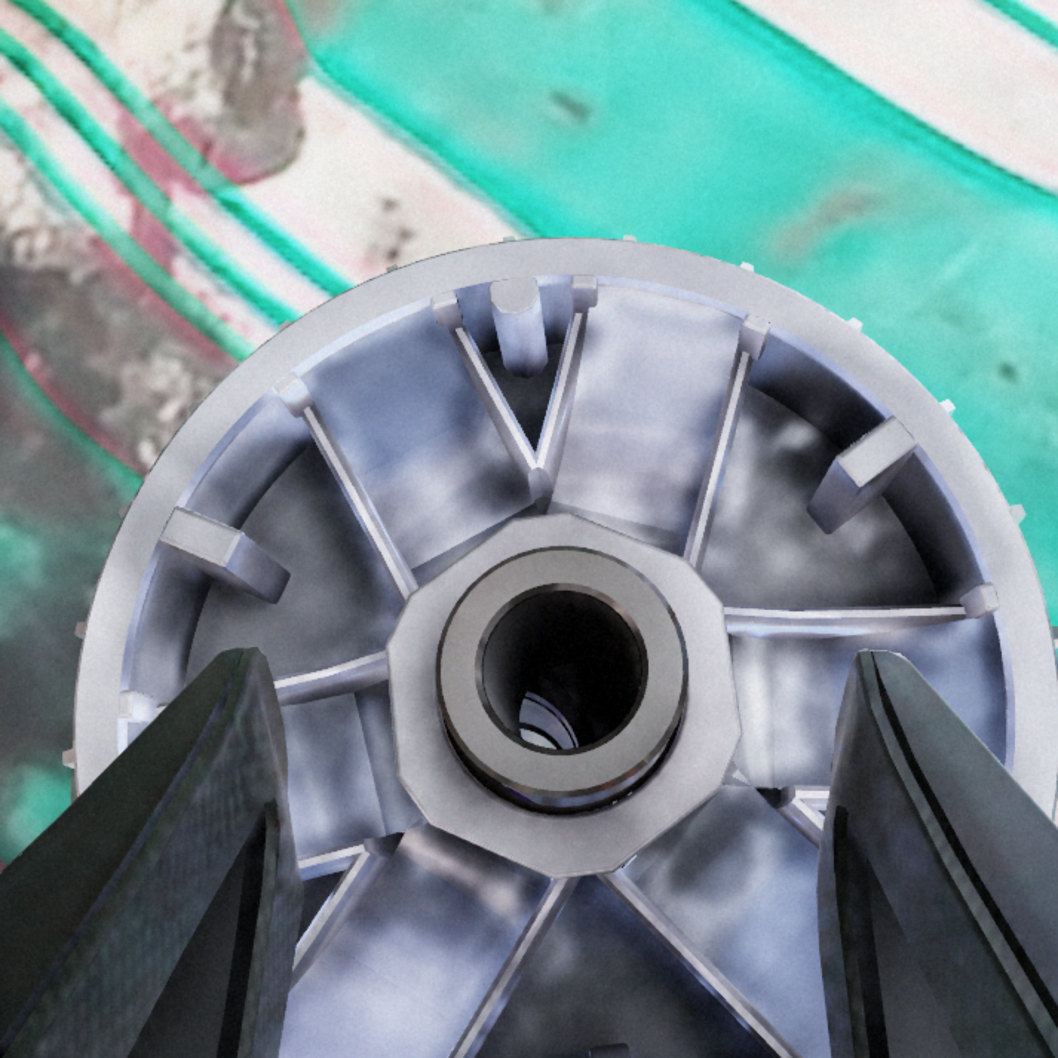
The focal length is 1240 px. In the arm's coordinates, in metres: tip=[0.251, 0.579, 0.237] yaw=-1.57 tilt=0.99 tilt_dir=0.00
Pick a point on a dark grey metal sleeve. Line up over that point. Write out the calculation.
Dark grey metal sleeve: pixel (600, 606)
Going straight down, the gripper lands at: (563, 806)
Error right in the image ~ 0.005 m
Error up in the image ~ 0.012 m
Image right, in the arm's axes = (cos(yaw), sin(yaw)) = (cos(-1.57), sin(-1.57)) = (0.001, -1.000)
Image up, in the arm's axes = (-sin(yaw), cos(yaw)) = (1.000, 0.001)
Move = error right * image right + error up * image up = 0.005 * (0.001, -1.000) + 0.012 * (1.000, 0.001) = (0.012, -0.005) m
Target = tip + move = (0.251, 0.579) + (0.012, -0.005) = (0.263, 0.574) m
Length of the move = sqrt(0.012**2 + (-0.005)**2) = 0.013 m
Lined up already (within 0.02 m)? 0.013 < 0.02, so yes
